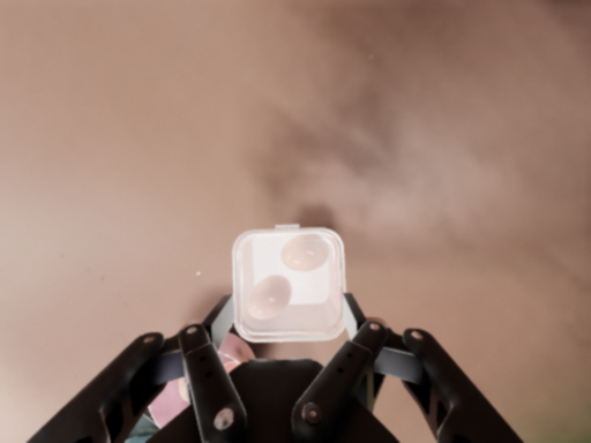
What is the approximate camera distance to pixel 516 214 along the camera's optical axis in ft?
0.706

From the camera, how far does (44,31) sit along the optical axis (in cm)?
20.2

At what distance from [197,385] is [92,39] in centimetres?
35.1

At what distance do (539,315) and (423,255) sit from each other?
0.168m

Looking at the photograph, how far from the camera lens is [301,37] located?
20.0cm

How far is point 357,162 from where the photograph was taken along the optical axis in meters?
0.212

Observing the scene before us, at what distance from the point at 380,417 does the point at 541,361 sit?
0.218 m

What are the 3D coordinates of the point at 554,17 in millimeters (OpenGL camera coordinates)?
(277, 218, -195)

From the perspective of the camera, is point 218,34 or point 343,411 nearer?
point 343,411

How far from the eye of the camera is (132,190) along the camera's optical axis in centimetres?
21.8

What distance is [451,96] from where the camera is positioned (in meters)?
0.203

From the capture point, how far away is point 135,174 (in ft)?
0.709

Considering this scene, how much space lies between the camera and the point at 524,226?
21.6cm

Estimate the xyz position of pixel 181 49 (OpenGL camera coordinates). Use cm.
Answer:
(-12.6, 19.2, -20.2)

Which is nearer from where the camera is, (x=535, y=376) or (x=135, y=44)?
(x=135, y=44)

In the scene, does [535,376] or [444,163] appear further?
[535,376]

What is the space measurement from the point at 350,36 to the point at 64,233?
1.341 feet

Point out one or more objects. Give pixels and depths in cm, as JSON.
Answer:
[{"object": "egg box lid", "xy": [283, 272], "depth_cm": 15.6}]
